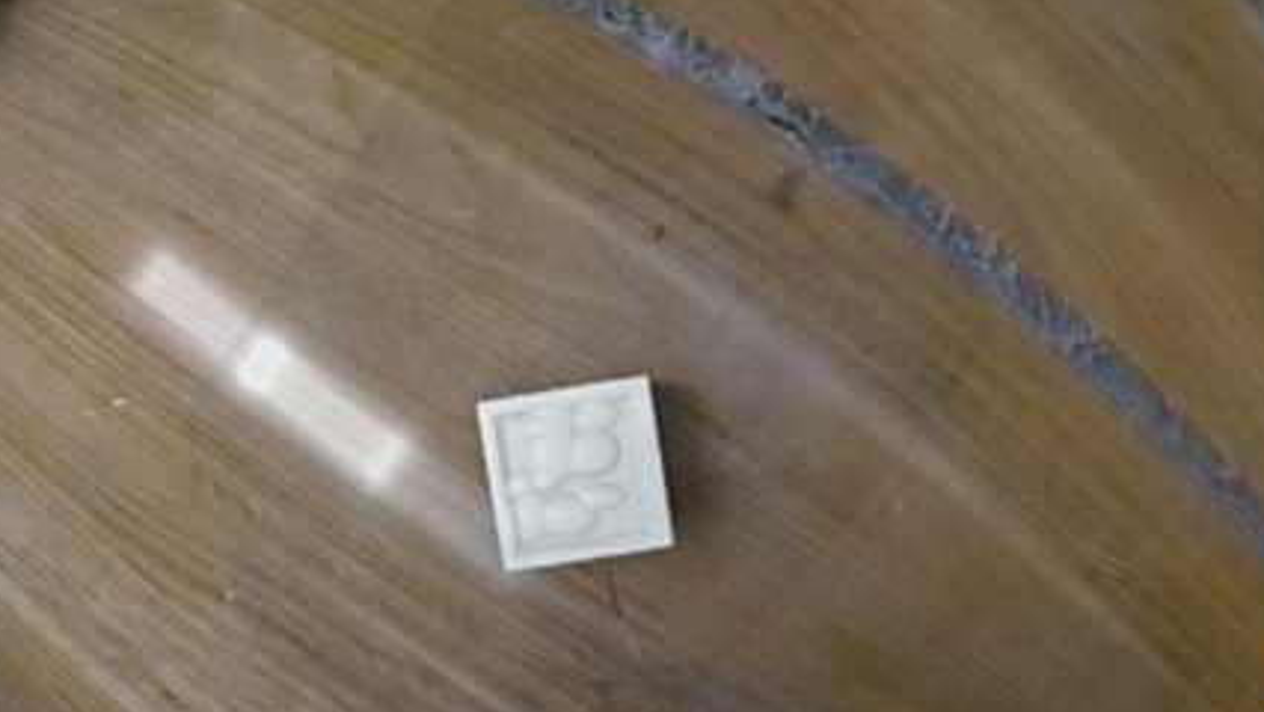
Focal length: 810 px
1. Judging by the image, how wide do you think the small white cube near (x=600, y=499) is in cm?
5
